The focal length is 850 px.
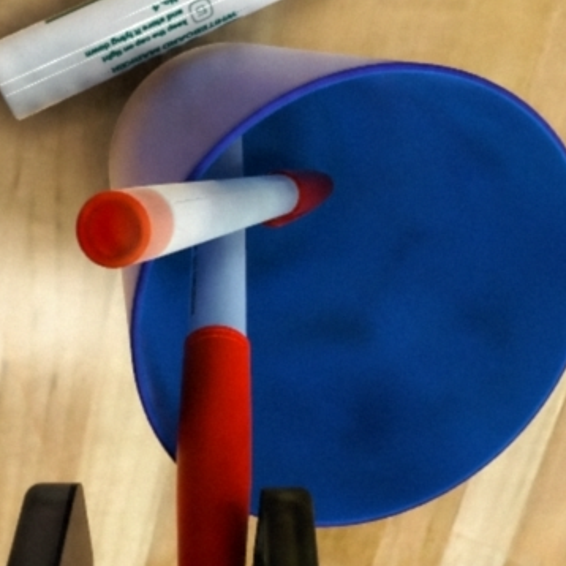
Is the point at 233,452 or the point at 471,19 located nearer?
the point at 233,452

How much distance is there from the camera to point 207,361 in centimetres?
14.1

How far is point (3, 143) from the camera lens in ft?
0.67

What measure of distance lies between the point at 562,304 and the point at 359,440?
0.05 meters

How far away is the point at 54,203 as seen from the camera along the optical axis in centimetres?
21.3

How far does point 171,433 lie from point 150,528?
13.3cm

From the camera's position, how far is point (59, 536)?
0.360ft

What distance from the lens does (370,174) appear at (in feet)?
0.70

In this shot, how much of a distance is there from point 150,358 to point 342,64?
0.205ft

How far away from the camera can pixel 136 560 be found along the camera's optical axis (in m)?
0.27

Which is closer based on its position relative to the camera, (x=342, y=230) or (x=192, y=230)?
(x=192, y=230)

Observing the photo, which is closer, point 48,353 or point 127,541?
point 48,353

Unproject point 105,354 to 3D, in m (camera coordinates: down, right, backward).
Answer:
(0.020, -0.049, -0.235)

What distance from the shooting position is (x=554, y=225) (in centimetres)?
15.5

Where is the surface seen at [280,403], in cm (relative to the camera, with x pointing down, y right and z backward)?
(2.5, -0.1, -18.2)

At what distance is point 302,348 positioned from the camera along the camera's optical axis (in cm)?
20.0

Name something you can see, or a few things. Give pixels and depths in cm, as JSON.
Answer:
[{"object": "white pen", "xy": [154, 230], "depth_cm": 8.5}]

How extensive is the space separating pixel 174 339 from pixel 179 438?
1.91 inches
